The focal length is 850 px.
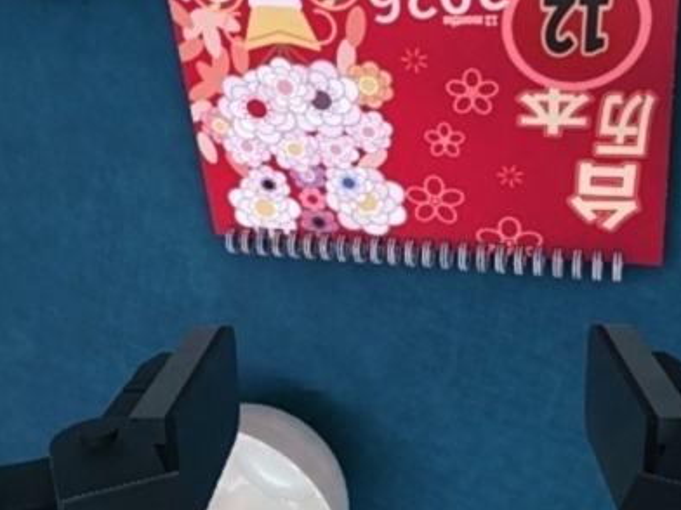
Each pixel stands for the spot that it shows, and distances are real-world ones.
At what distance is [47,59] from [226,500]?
10.36 inches

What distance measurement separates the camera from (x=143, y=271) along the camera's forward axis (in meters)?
0.47

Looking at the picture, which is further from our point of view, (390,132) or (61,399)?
(61,399)

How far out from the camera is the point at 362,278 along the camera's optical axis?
423mm

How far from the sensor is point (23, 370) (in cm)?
54.1

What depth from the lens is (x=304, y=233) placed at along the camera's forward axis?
41.6 cm

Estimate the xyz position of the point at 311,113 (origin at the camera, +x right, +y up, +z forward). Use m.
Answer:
(-0.013, 0.064, 0.381)

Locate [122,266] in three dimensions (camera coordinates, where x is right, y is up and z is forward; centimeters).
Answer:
(-12.1, -0.6, 47.7)

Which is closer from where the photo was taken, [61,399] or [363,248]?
[363,248]

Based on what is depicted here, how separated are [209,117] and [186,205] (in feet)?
0.20

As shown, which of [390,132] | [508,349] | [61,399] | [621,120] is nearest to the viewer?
[621,120]

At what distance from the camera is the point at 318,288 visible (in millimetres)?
435

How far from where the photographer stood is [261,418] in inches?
16.96

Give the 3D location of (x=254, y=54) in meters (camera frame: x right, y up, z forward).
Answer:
(-0.038, 0.090, 0.377)

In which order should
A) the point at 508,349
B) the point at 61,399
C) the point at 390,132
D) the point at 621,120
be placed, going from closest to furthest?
the point at 621,120 < the point at 390,132 < the point at 508,349 < the point at 61,399

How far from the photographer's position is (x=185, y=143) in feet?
1.41

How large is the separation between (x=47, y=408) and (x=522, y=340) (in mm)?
310

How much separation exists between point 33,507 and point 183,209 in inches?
13.64

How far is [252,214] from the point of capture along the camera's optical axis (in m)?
0.42

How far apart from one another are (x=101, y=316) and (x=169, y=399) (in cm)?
39.1

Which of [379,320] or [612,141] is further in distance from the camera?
[379,320]

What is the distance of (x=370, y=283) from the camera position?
0.42 m

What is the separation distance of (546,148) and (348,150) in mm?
90
